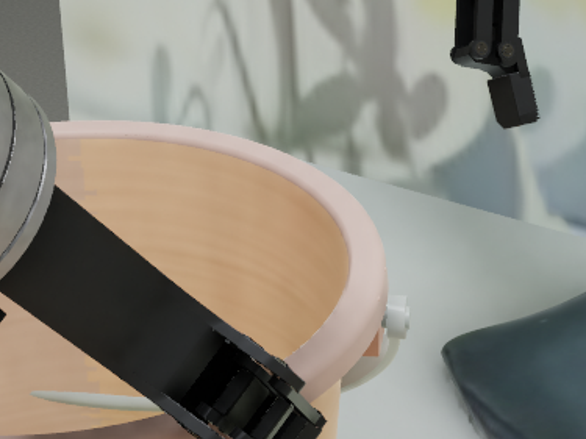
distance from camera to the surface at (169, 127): 67 cm
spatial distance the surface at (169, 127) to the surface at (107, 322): 22 cm
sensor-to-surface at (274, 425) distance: 49 cm
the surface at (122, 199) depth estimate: 68 cm
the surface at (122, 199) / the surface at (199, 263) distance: 3 cm
